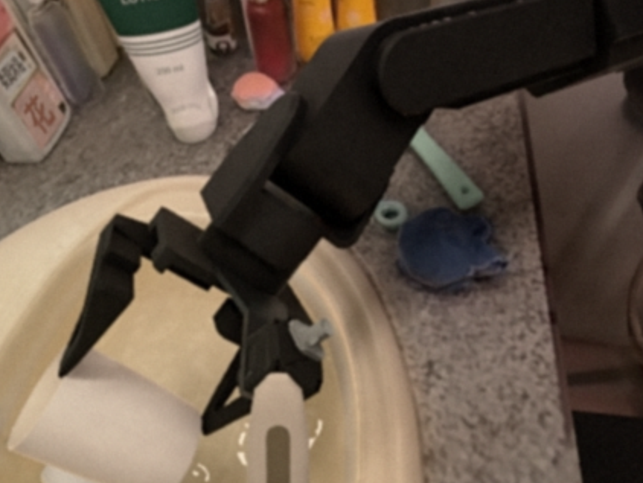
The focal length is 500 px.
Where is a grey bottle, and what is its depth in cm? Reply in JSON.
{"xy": [70, 60], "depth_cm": 59.8}
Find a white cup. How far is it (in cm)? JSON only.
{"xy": [118, 419], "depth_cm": 27.8}
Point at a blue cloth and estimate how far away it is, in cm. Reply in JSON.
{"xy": [436, 253], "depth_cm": 40.5}
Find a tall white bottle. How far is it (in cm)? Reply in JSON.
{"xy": [25, 122], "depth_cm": 55.4}
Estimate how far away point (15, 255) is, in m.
0.485
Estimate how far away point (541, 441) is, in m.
0.339
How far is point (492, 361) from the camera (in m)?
0.377
